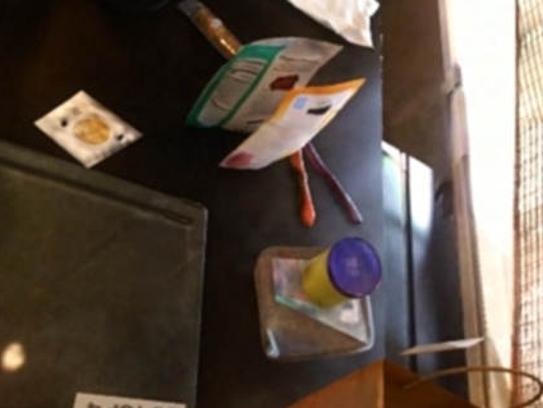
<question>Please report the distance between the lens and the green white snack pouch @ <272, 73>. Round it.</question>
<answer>The distance from the camera to the green white snack pouch @ <272, 73> is 86 centimetres.</answer>
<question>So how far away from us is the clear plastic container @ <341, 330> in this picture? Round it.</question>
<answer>Seen from the camera, the clear plastic container @ <341, 330> lies at a depth of 81 centimetres.</answer>
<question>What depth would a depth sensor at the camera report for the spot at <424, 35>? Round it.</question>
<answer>Relative to the camera, the spot at <424, 35> sits at a depth of 225 centimetres.</answer>
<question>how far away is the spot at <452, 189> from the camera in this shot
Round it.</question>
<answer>The spot at <452, 189> lies at roughly 179 centimetres from the camera.</answer>
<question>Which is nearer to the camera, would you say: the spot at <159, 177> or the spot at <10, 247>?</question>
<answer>Depth-wise, of the spot at <159, 177> and the spot at <10, 247>, the nearer is the spot at <10, 247>.</answer>
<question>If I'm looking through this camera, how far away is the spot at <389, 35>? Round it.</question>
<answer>In this image, the depth of the spot at <389, 35> is roughly 248 centimetres.</answer>
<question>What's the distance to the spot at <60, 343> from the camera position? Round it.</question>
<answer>Along the camera's viewing axis, the spot at <60, 343> is 65 centimetres out.</answer>
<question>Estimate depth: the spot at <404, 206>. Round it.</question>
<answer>Measured from the camera, the spot at <404, 206> is 163 centimetres away.</answer>
